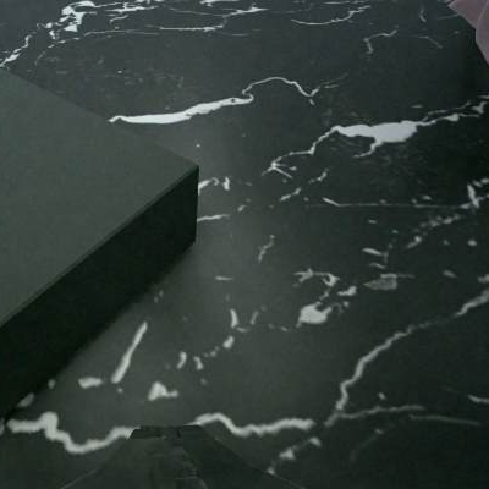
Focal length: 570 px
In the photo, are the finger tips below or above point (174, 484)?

Above

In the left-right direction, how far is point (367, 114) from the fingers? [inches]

2.7 inches right

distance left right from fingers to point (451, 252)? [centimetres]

7.5 centimetres right

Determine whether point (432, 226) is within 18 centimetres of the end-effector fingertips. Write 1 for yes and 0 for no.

1

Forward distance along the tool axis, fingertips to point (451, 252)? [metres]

Roughly 0.061 metres

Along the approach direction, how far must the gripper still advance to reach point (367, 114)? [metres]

Roughly 0.125 metres

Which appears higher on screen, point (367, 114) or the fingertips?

Point (367, 114)

